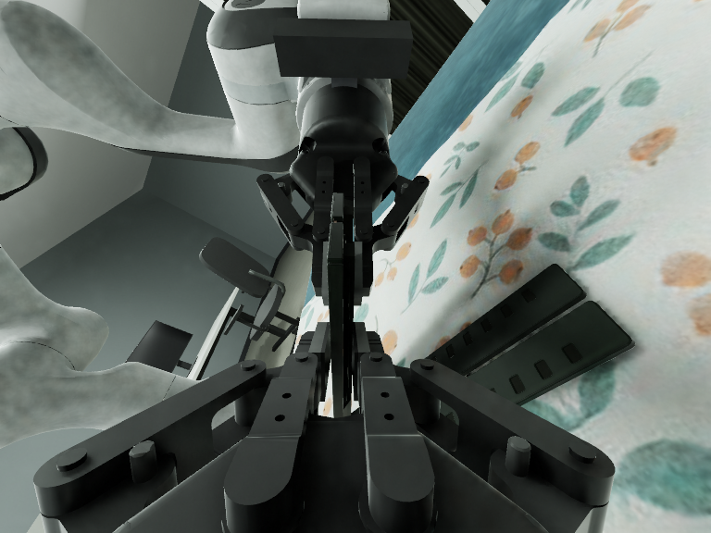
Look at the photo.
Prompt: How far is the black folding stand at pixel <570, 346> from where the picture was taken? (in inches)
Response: around 6.1 in

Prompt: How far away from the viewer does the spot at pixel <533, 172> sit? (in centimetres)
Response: around 24.8 cm

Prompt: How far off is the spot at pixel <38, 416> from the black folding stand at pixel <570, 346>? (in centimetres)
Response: around 64.2 cm

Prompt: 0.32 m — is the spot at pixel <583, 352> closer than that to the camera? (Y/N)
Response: Y

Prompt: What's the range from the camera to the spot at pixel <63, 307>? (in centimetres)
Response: around 50.2 cm

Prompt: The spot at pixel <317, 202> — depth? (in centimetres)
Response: around 20.1 cm

